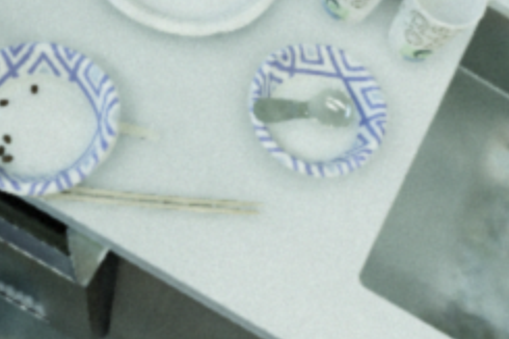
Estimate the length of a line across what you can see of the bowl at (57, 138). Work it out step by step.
Real size ≈ 15.0 cm
Opposite edges: (33, 41), (33, 194)
Size in the image = 194 - 41 = 153 px
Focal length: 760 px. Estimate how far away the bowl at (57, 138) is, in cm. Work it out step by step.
Depth = focal length * real size / size in the image = 760 * 15.0 / 153 = 74.5 cm
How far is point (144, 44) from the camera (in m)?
0.812
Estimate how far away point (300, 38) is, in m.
0.870
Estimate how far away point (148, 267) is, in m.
0.738
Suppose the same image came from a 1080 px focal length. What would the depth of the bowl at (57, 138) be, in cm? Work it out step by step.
Depth = focal length * real size / size in the image = 1080 * 15.0 / 153 = 105.9 cm
